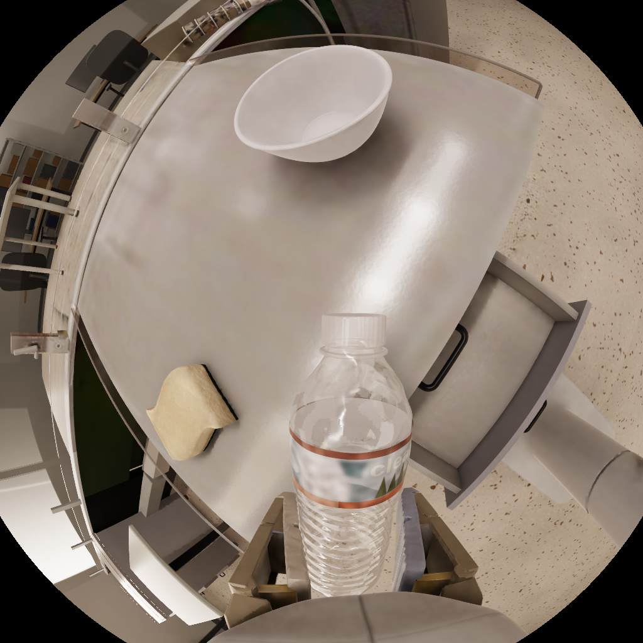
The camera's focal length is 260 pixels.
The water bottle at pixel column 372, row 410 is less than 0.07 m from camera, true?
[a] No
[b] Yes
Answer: [a] No
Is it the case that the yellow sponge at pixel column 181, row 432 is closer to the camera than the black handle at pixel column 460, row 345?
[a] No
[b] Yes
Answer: [b] Yes
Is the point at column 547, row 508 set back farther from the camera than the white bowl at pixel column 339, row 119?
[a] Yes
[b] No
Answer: [a] Yes
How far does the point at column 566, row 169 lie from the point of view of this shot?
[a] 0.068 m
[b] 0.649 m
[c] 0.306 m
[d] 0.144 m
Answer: [b] 0.649 m
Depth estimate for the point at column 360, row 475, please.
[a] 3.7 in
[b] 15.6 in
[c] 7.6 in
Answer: [a] 3.7 in
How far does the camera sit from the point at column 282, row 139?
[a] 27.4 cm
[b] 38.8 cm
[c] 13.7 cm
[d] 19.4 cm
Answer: [d] 19.4 cm
